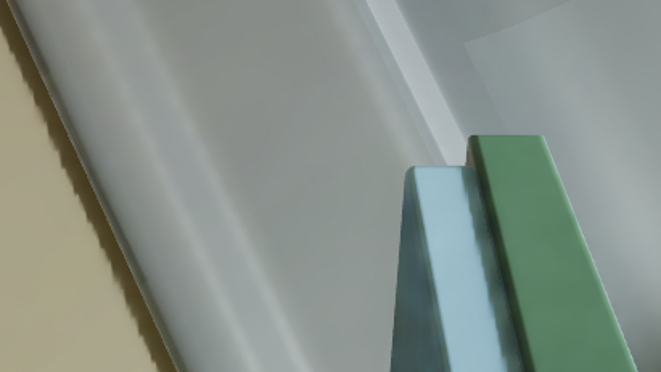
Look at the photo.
Along the viewing direction, how far away is pixel (x=103, y=263) (centimetres)?
20.1 centimeters
Distance of pixel (x=163, y=62) from the lens (centimetres)?
20.2 centimeters
Can you estimate how far pixel (x=406, y=152) is from pixel (x=57, y=356) (centimetres)?
4.5 centimeters
Given pixel (x=631, y=126) and pixel (x=57, y=356), return the one closer to the camera.
pixel (x=57, y=356)
How far away does pixel (x=406, y=152) sit from the point where this was shot (centimetres)?
20.0 centimeters
